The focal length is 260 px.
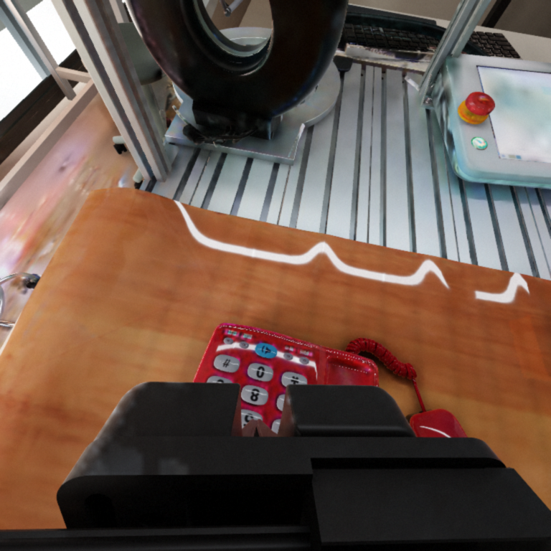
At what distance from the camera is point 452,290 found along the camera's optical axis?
31.2 cm

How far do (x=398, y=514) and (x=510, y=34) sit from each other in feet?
3.146

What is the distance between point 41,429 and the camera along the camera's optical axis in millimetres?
229

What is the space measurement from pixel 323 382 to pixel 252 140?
1.119ft

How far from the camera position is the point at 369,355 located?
27.4 centimetres

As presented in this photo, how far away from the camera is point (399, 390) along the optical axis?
26.2 centimetres

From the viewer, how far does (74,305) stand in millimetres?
276

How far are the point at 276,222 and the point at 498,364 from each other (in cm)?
29.9

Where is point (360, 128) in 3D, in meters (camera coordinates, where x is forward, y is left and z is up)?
(0.439, -0.146, 0.252)

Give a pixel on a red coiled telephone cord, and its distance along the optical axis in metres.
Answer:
(379, 350), 0.263 metres

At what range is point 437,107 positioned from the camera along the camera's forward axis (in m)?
0.435

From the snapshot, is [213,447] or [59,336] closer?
[213,447]

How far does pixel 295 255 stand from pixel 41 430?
0.299m

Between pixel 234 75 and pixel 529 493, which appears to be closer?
pixel 529 493

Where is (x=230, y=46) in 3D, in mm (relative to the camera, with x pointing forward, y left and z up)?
(336, 59, 301)

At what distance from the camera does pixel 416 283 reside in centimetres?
31.3

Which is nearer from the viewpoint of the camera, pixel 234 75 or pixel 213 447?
pixel 213 447

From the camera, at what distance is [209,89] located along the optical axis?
1.118 ft
